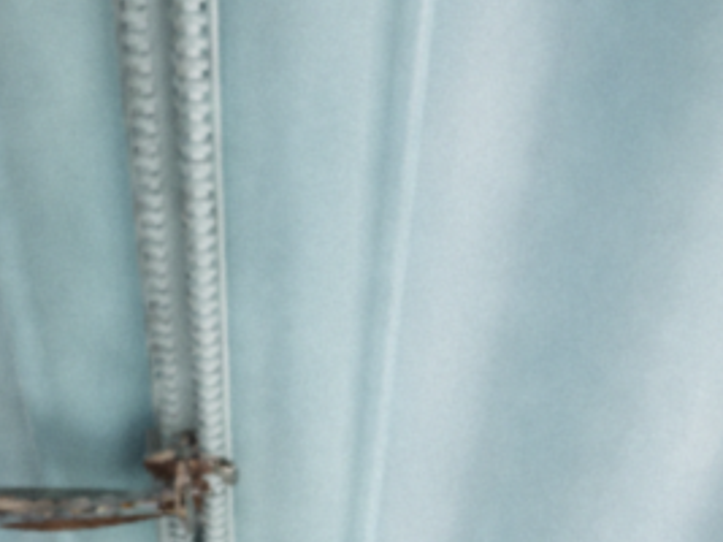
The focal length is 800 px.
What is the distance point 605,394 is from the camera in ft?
0.319

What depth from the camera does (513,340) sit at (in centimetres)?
9.6

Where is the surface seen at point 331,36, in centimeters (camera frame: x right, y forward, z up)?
(-0.3, 7.3, 2.0)

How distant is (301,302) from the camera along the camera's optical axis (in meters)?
0.085

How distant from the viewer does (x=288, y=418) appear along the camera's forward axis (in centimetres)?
9.2

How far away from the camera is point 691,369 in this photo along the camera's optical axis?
96 millimetres

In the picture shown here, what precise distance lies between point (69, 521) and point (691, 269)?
76 millimetres

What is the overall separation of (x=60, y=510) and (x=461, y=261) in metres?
0.054

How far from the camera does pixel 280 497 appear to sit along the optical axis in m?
0.097

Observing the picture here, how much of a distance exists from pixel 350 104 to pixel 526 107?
18mm

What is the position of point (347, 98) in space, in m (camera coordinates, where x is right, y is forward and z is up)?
(-0.002, 0.075, 0.015)

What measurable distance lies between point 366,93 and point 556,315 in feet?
0.114

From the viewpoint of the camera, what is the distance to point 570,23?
0.081 m

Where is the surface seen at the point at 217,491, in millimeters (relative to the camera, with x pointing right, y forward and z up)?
(-18, 96, -27)

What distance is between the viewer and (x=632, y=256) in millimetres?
89

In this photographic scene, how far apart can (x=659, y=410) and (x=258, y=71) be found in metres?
0.059

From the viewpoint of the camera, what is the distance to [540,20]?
80 millimetres
